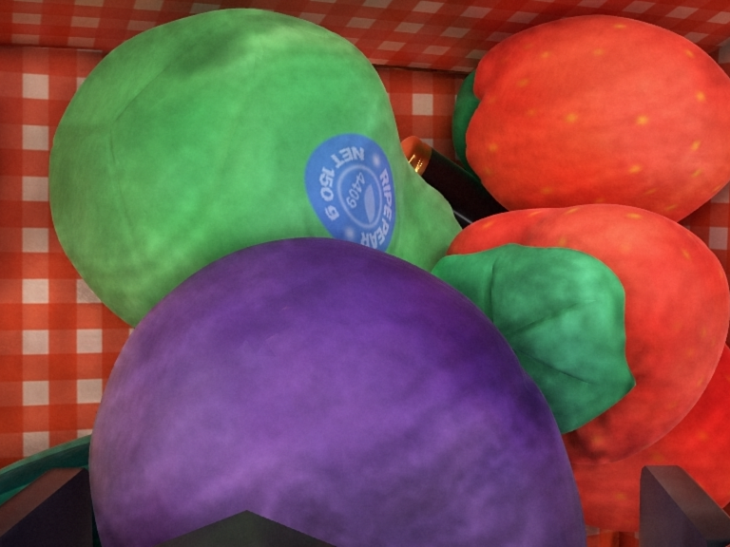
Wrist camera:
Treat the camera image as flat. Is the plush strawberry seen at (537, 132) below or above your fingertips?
above
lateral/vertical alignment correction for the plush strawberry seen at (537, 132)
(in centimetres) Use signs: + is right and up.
(3.1, 6.6)
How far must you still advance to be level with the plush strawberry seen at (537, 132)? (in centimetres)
2.7
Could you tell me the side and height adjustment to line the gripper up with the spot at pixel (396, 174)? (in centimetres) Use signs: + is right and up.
(0.4, 5.7)
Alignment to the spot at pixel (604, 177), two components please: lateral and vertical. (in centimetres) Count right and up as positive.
(4.4, 5.7)
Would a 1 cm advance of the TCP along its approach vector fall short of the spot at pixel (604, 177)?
yes
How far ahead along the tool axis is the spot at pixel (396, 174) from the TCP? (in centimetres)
1.1
